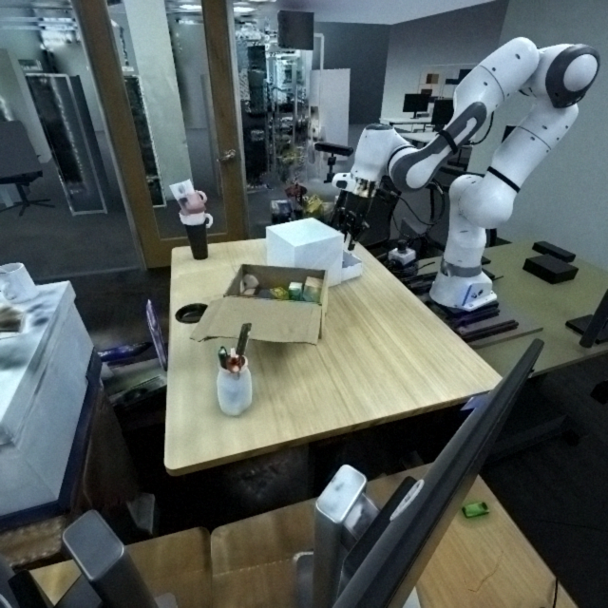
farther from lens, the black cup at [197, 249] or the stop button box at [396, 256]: The stop button box.
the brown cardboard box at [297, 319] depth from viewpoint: 75.4 cm.
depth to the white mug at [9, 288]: 86.0 cm.
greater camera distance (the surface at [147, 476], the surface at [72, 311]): The surface at [147, 476].
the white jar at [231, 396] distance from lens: 64.0 cm.
